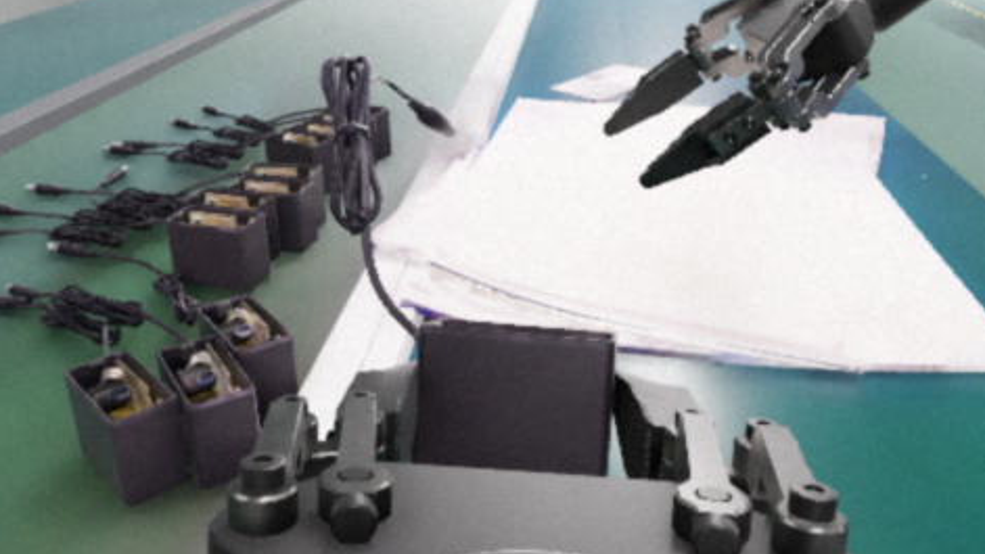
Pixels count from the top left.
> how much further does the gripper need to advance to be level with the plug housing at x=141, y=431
7.4 cm in the pointing direction.
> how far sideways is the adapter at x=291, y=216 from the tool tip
Maybe 13.3 cm to the left.
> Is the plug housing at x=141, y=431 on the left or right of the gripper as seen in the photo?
From what I can see, left.
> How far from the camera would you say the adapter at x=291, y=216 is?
Maybe 53.9 cm.
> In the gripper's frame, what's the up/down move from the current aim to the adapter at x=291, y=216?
Just 0.5 cm up.
